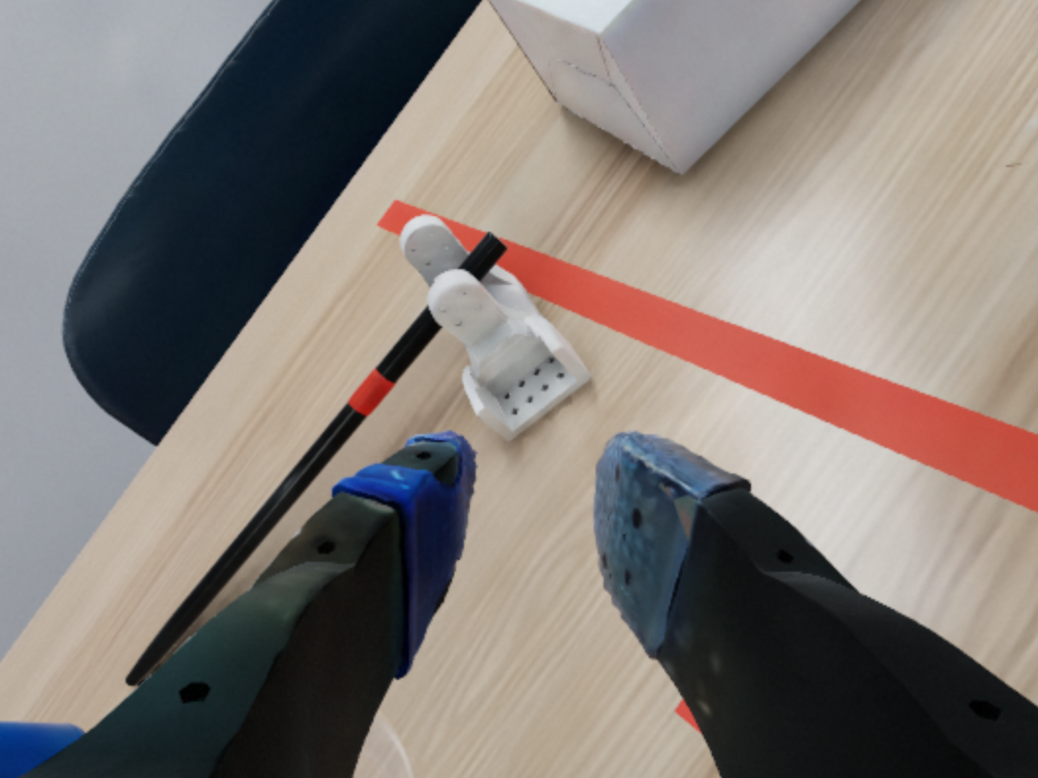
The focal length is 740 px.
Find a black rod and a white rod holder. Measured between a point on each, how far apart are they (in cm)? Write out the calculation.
Black rod: pixel (362, 409), depth ~ 33.8 cm
White rod holder: pixel (488, 323), depth ~ 30.0 cm
Difference across the image ~ 6.6 cm
Depth difference = 33.8 - 30.0 = 3.8 cm
Distance = sqrt(difference across the image**2 + depth difference**2) = sqrt(6.6**2 + 3.8**2) = 7.6 cm
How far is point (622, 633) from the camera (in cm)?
24.6
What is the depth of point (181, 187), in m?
0.540
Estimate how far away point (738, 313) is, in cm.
27.4
